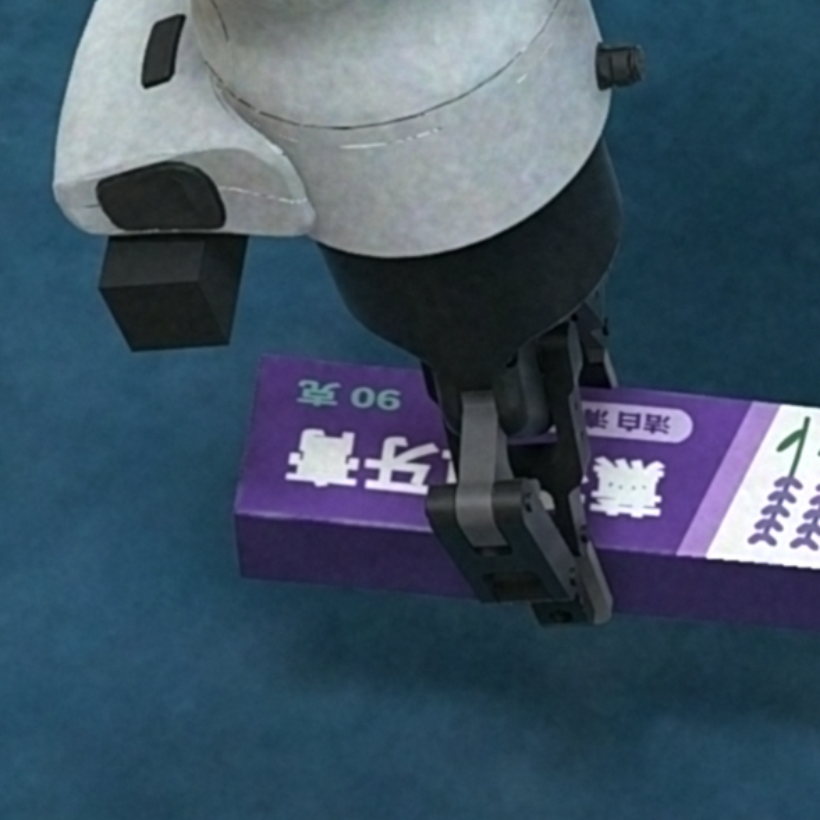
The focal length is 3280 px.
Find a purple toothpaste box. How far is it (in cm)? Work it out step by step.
Pixel: (737, 549)
Edges: (732, 623), (753, 401)
Apparent size = √((753 - 732)² + (623 - 401)²) = 223 px
Actual size ≈ 6.2 cm
Depth = focal length · actual size / apparent size = 3280 · 6.2 / 223 = 91.2 cm
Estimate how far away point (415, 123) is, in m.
0.723
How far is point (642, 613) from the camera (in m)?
0.909
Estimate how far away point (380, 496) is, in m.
0.890
